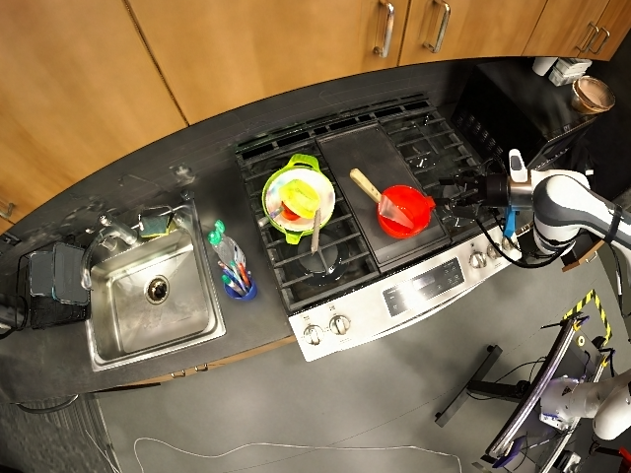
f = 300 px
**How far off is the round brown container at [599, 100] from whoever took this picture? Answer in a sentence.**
The scene depth at the round brown container at [599, 100] is 73.2 centimetres.

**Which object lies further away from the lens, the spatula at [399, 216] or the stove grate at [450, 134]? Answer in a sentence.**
Ranking the spatula at [399, 216] and the stove grate at [450, 134] by depth, the farther comes out as the stove grate.

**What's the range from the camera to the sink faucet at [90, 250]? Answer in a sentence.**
From where the picture was taken, the sink faucet at [90, 250] is about 71.2 centimetres away.

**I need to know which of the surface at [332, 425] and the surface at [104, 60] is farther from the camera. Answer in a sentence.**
When the surface at [332, 425] and the surface at [104, 60] are compared by camera distance, the farther is the surface at [332, 425].

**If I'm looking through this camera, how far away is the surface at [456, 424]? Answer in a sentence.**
Seen from the camera, the surface at [456, 424] lies at a depth of 135.5 centimetres.

